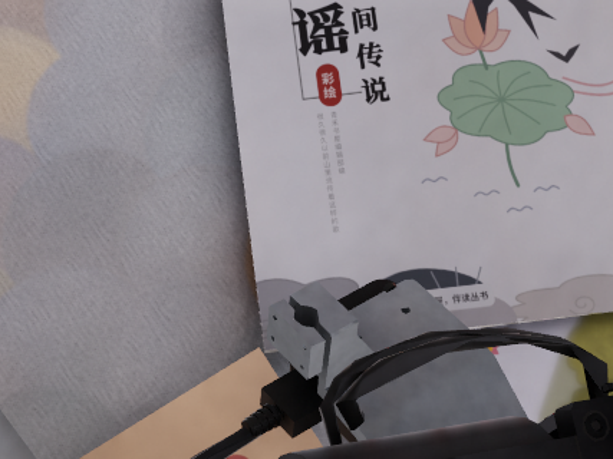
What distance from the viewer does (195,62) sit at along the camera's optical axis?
0.624 metres

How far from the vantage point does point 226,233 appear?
606 mm

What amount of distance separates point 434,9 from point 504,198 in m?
0.084

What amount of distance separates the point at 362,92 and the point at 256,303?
96mm

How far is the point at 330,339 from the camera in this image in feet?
1.410

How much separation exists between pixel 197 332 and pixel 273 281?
36 millimetres

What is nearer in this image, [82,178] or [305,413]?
[305,413]

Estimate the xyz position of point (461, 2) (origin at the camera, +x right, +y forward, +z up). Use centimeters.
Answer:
(6.4, 61.9, 9.3)

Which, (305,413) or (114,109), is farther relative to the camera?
(114,109)

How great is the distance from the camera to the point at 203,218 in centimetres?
60.7

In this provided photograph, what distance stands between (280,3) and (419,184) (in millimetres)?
96

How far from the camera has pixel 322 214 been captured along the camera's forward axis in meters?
0.599

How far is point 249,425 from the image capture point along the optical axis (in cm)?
44.8

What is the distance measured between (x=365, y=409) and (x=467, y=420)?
0.031 metres

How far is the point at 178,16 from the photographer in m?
0.628

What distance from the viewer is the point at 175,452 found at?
20.95 inches

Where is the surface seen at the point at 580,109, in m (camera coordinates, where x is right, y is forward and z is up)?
(0.110, 0.608, 0.048)

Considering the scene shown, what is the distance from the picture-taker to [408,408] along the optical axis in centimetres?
44.2

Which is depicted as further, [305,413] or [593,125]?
[593,125]

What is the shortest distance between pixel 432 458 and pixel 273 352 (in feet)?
0.850

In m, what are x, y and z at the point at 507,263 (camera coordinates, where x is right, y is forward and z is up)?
(0.079, 0.595, -0.013)
